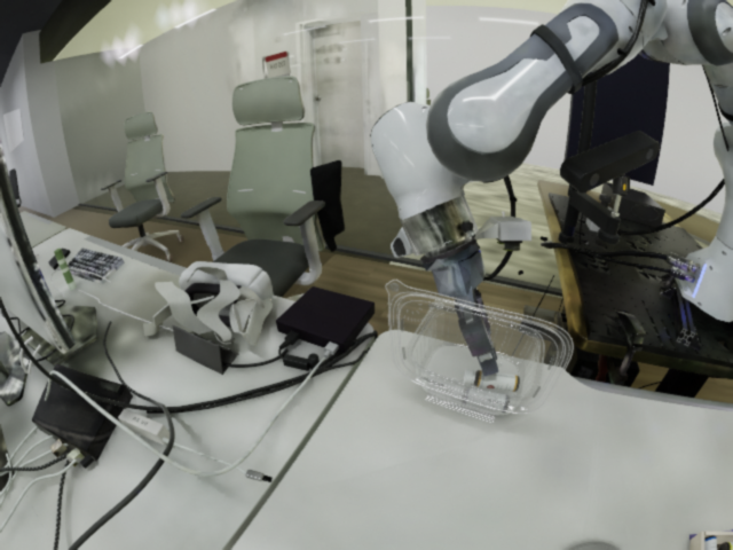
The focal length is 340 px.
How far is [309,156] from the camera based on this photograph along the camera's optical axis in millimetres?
1323

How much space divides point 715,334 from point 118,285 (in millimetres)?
1388

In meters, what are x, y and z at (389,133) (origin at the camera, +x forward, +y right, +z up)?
(0.362, 0.027, 0.162)

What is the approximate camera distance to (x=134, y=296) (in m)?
0.66

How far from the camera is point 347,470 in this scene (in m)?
0.34

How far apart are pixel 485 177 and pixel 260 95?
1333 mm

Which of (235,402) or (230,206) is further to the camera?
(230,206)

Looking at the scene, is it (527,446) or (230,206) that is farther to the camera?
(230,206)

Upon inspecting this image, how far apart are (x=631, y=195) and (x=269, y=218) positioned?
1581mm

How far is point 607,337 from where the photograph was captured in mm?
453

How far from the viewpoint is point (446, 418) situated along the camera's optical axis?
40.1cm

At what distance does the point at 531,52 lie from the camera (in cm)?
23.3

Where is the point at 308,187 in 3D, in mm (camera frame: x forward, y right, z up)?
(1366, -243, 368)

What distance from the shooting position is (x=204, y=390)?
44.2 centimetres

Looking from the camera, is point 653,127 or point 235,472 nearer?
point 235,472

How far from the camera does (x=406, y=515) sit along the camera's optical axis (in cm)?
29.2

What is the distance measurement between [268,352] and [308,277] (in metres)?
0.89
